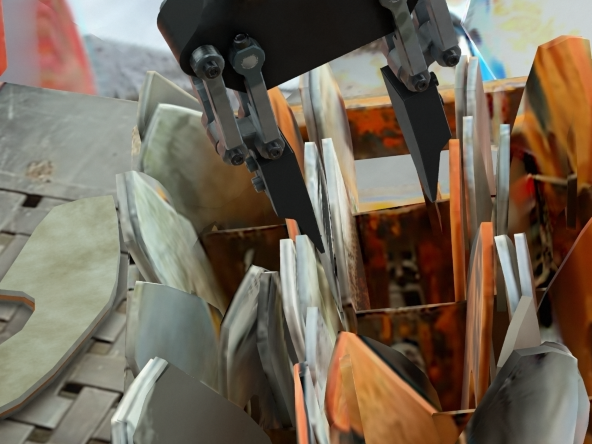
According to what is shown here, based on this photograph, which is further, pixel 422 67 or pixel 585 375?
pixel 585 375

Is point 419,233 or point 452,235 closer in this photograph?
point 452,235

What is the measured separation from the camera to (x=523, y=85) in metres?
0.996

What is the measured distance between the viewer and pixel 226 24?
0.649 m

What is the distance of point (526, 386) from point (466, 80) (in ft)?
0.702

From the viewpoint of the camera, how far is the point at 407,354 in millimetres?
918

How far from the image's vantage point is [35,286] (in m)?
1.121

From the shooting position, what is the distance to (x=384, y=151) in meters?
1.020

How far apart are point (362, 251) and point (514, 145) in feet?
0.360

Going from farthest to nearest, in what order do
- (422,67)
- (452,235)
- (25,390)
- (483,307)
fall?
(25,390) → (452,235) → (483,307) → (422,67)

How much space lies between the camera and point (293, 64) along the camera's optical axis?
670mm

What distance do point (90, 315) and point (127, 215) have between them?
242 millimetres

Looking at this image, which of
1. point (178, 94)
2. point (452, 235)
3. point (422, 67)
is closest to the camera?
point (422, 67)

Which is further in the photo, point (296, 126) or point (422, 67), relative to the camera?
point (296, 126)

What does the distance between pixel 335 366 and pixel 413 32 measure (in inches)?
6.11

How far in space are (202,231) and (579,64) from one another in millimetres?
193

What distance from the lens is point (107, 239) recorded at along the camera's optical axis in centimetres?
114.2

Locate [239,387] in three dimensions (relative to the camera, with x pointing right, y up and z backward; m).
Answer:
(-0.024, -0.069, -0.856)

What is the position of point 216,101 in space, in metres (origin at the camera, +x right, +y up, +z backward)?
(-0.026, 0.039, -0.659)

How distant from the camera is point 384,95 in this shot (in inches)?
39.68

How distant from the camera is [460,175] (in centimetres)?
87.7

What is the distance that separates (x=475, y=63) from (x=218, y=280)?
0.165 m

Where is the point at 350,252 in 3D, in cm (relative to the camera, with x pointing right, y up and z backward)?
(2.4, -1.4, -91.2)
